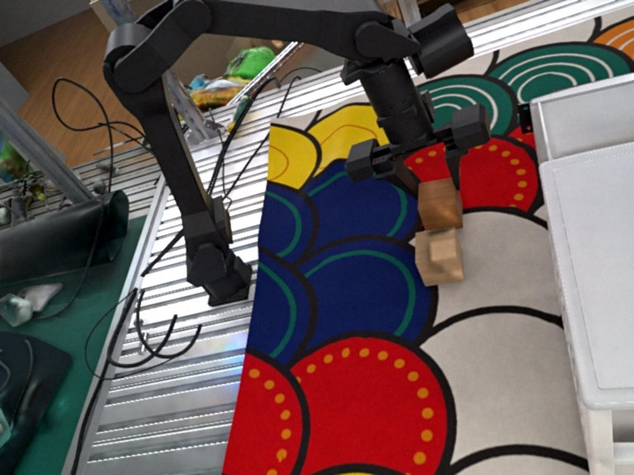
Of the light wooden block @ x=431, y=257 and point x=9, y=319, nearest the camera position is the light wooden block @ x=431, y=257.
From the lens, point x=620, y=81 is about 559 millimeters away.
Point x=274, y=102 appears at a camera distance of 1181 millimeters.
